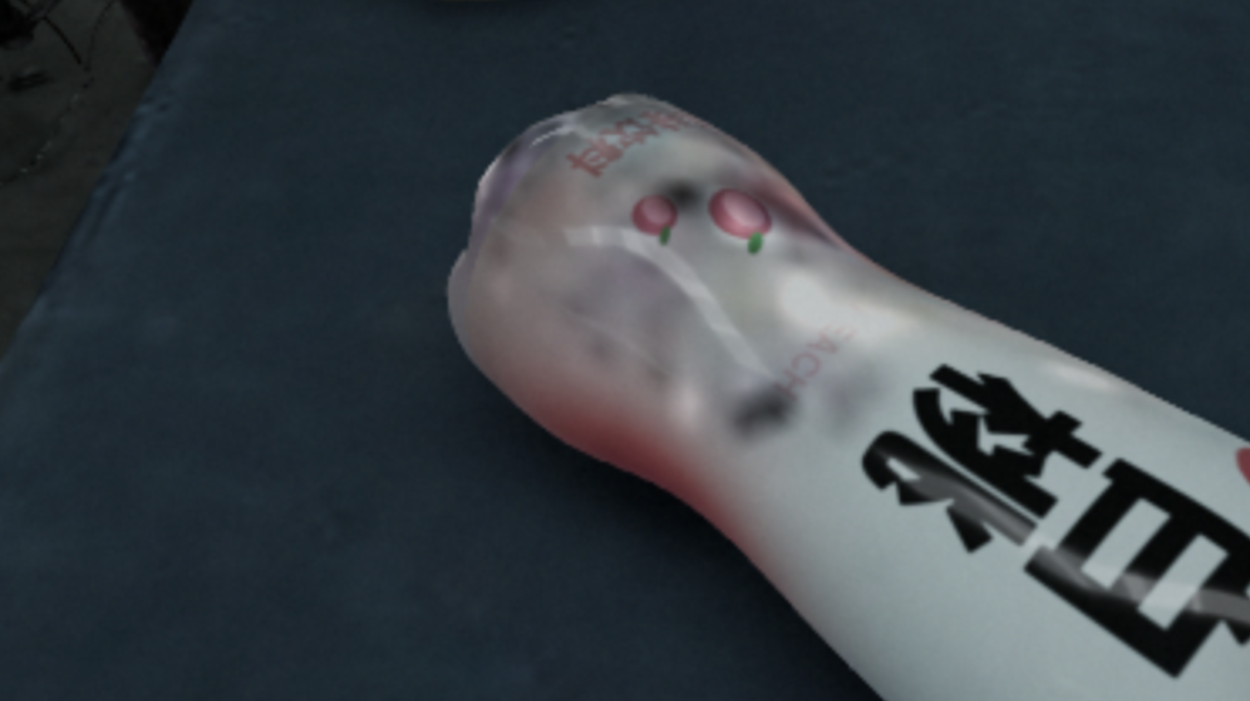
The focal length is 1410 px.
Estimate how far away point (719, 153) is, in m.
0.255
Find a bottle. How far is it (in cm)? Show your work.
Position in the image: (803, 409)
Edge pixels: (876, 693), (1094, 365)
Apparent span = sqrt((1094 - 876)^2 + (693 - 365)^2) = 394 px
Actual span ≈ 6.0 cm
Depth = focal length * actual span / apparent span = 1410 * 6.0 / 394 = 21.5 cm
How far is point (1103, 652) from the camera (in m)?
0.185
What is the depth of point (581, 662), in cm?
26.2
